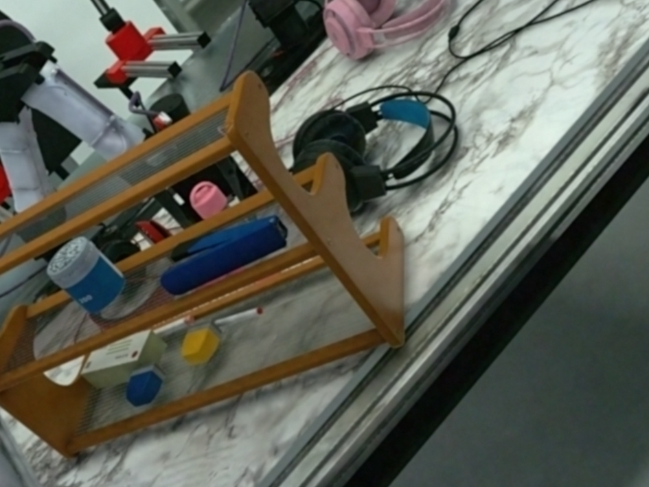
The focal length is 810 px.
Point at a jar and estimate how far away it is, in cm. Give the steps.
Location: (90, 287)
Edge pixels: (76, 302), (113, 265)
Apparent size = sqrt((113 - 76)**2 + (302 - 265)**2) = 52 px
Actual size ~ 6.2 cm
Distance from the camera = focal length * actual size / apparent size = 810 * 6.2 / 52 = 96.6 cm
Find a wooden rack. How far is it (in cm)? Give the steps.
Location: (296, 313)
Edge pixels: (87, 173), (220, 401)
Apparent size = sqrt((220 - 87)**2 + (401 - 173)**2) = 264 px
Actual size ~ 30.0 cm
Distance from the camera = focal length * actual size / apparent size = 810 * 30.0 / 264 = 92.0 cm
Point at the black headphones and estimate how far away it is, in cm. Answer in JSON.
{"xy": [327, 134], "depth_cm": 108.8}
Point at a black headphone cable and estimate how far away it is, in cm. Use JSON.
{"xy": [457, 27], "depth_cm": 124.5}
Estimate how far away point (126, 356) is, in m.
1.073
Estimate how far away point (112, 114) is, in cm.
121.8
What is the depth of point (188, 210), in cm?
118.6
